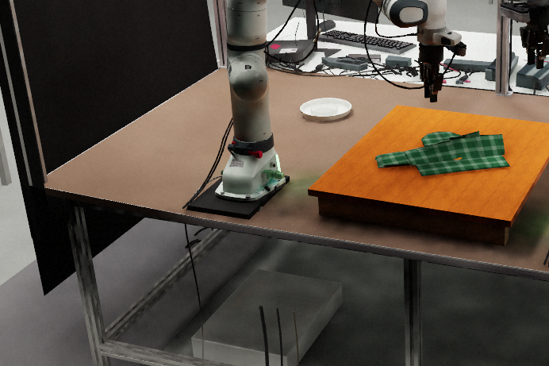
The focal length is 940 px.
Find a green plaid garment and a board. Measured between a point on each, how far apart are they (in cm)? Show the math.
Green plaid garment: at (466, 156), depth ≈ 277.9 cm
Board: at (481, 201), depth ≈ 254.3 cm
Offset in the image plane ≈ 12.5 cm
Depth offset = 277.9 - 254.3 = 23.6 cm
Distance = √(offset in the image plane² + depth offset²) = √(12.5² + 23.6²) = 26.7 cm
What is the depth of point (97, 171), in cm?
297.6
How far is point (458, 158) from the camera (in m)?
2.769
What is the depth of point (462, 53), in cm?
280.8
